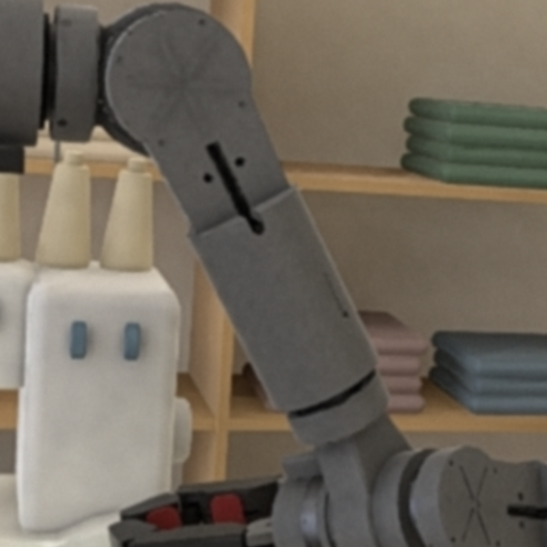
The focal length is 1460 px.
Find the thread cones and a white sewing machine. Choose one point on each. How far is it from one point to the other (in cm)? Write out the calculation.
Thread cones: pixel (70, 241), depth ~ 134.3 cm
White sewing machine: pixel (123, 410), depth ~ 127.5 cm
Gap across the image ~ 16.4 cm
Depth gap = 134.3 - 127.5 = 6.8 cm
Total distance = sqrt(gap across the image**2 + depth gap**2) = sqrt(16.4**2 + 6.8**2) = 17.8 cm
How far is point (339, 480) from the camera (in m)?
0.918
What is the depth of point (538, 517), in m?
1.009
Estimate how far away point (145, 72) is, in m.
0.848
